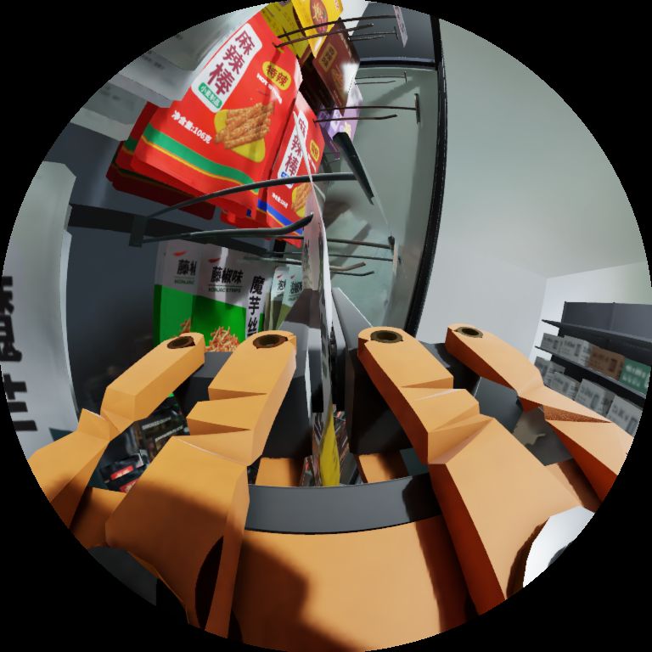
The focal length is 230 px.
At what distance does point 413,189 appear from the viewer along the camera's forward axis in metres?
0.49

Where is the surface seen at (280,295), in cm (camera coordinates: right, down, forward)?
(-9.6, -6.4, 47.0)

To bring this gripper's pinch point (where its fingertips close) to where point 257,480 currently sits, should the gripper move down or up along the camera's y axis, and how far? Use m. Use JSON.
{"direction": "down", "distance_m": 0.040}

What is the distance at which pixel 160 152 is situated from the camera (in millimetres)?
106

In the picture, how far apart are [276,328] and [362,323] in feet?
1.28

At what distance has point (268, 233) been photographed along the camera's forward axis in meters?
0.15

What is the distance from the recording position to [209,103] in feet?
0.37

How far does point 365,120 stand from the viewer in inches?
19.72

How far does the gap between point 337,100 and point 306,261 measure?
0.44 meters

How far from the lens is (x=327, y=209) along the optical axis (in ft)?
1.91

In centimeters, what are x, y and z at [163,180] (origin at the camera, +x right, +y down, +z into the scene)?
(-13.9, -12.4, 12.9)

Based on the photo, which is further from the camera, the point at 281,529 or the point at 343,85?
the point at 343,85

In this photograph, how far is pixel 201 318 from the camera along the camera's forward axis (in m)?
0.31

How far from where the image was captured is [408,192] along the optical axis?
1.624 ft

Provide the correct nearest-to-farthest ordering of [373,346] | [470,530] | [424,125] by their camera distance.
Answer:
[470,530], [373,346], [424,125]

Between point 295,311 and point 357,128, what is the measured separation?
765 millimetres

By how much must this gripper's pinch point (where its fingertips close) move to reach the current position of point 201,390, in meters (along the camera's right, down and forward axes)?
(-0.021, 0.019, -0.073)

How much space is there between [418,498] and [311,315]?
0.06 metres

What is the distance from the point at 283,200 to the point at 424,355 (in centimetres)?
35.3

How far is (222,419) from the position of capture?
0.067ft

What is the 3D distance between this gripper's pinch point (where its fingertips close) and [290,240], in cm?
33.0

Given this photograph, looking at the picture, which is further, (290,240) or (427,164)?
(427,164)

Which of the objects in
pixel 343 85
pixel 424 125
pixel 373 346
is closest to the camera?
pixel 373 346

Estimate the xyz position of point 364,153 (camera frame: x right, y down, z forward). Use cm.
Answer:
(11.3, -50.5, 52.0)

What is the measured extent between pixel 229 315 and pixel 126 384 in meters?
0.36

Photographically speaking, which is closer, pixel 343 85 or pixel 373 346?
pixel 373 346

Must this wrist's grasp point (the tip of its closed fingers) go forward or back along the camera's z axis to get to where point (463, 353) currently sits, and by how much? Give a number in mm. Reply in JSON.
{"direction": "back", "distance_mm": 73}
